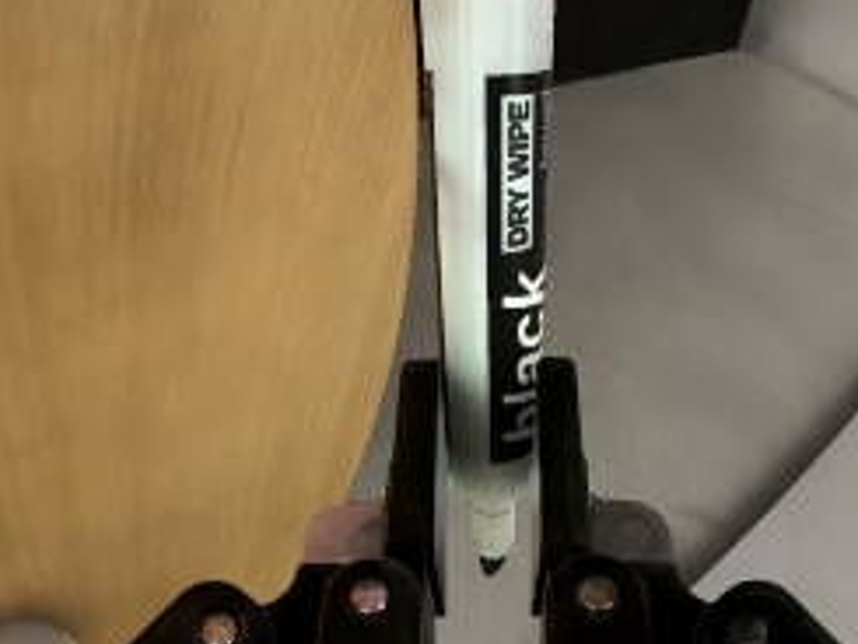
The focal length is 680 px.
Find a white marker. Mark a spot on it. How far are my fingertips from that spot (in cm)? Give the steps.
Where the fingertips would meet: at (489, 395), depth ≈ 11.8 cm
White marker: at (488, 110), depth ≈ 8.4 cm
Ahead = object depth - fingertip depth = 8.4 - 11.8 = -3.4 cm
Right of the fingertips ≈ 0.0 cm
Down from the fingertips ≈ -4.0 cm
Total distance = sqrt(ahead^2 + right^2 + down^2) = sqrt((-3.4)^2 + 0.0^2 + (-4.0)^2) = 5.2 cm
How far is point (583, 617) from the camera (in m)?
0.07
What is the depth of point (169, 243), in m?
0.17
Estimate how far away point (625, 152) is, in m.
1.08
